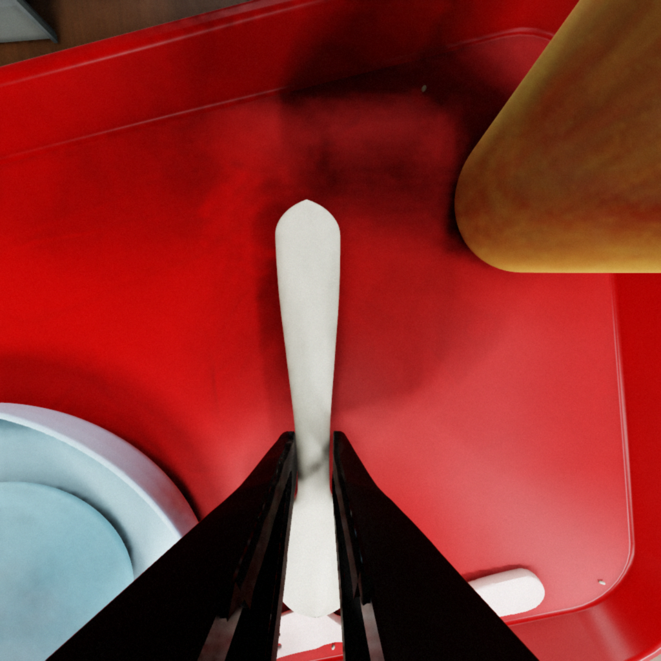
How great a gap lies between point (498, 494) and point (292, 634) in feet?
0.419

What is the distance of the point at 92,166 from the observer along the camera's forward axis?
95mm

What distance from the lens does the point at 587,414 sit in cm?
10.9

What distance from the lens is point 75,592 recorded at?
0.272 feet

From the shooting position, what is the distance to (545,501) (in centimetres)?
11.5

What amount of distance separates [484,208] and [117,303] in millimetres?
148

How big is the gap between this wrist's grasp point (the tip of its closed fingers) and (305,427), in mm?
13

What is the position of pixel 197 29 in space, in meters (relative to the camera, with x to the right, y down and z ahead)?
(-0.043, -0.099, 0.076)

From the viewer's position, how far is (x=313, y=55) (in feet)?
0.280

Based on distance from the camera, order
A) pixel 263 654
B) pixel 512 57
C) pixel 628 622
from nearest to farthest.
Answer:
pixel 263 654, pixel 512 57, pixel 628 622

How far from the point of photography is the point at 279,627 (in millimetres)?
60

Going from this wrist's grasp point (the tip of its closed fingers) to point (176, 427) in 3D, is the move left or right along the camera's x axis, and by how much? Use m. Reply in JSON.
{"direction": "left", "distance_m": 0.066}

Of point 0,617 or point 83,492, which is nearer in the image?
point 0,617

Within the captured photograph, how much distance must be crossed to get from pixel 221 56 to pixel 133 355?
0.121 m

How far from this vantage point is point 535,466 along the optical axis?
0.112 meters

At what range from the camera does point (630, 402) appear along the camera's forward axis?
106 millimetres

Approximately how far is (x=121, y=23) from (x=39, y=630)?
0.216 m

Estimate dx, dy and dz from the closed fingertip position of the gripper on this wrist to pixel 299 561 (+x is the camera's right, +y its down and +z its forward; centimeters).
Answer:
(-0.6, 4.7, 0.2)

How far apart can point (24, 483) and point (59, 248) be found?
0.103 metres

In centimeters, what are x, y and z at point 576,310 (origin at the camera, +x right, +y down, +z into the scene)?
(10.9, -0.9, 10.3)

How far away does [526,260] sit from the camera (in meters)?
0.075

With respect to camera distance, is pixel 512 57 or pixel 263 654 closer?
pixel 263 654

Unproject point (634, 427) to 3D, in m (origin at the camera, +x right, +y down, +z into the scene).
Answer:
(0.141, 0.045, 0.108)

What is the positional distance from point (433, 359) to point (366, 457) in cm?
5.6

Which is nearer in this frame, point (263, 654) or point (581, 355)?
point (263, 654)

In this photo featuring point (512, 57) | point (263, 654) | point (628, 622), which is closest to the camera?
point (263, 654)

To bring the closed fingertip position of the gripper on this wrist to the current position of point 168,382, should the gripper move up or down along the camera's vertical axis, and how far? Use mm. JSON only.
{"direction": "up", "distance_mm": 22}
